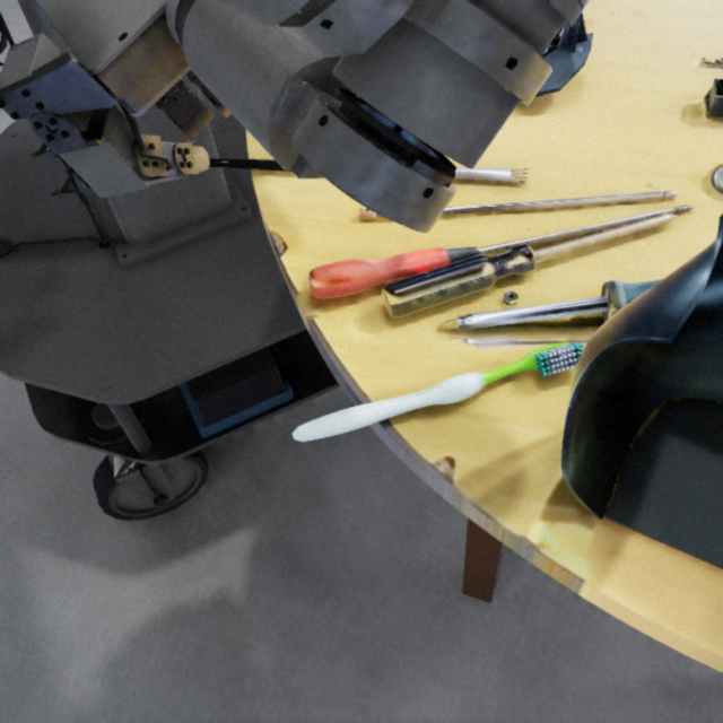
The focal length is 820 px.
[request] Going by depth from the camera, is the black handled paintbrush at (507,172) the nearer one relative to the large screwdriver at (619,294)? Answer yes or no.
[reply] No.
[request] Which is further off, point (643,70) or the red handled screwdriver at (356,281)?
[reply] Point (643,70).
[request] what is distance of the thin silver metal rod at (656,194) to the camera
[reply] 519 mm.
